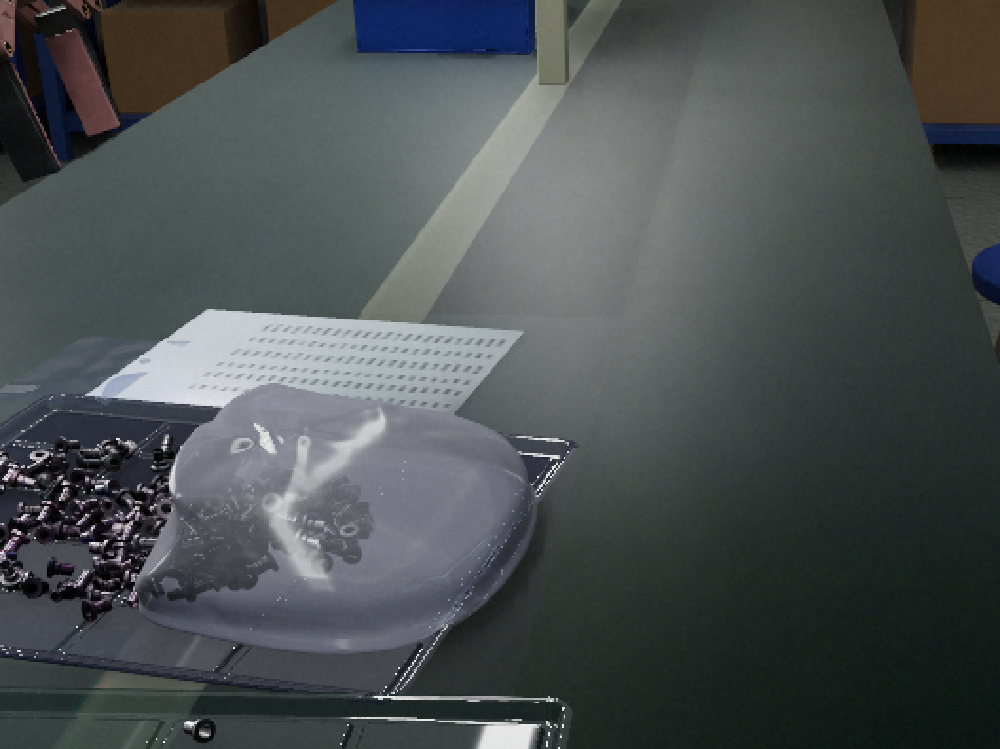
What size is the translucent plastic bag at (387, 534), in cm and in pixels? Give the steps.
Real span ≈ 14.9 cm
Edge pixels: (167, 498), (521, 557)
Span in pixels = √((521 − 167)² + (557 − 498)²) = 359 px
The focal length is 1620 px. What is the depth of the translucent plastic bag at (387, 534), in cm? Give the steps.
Distance from the camera = focal length × real span ÷ span in pixels = 1620 × 14.9 ÷ 359 = 67.2 cm
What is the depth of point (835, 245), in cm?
117.3
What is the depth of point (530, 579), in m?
0.715
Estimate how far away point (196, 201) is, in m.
1.276
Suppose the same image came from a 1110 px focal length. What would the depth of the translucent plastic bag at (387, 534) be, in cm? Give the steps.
Distance from the camera = focal length × real span ÷ span in pixels = 1110 × 14.9 ÷ 359 = 46.1 cm
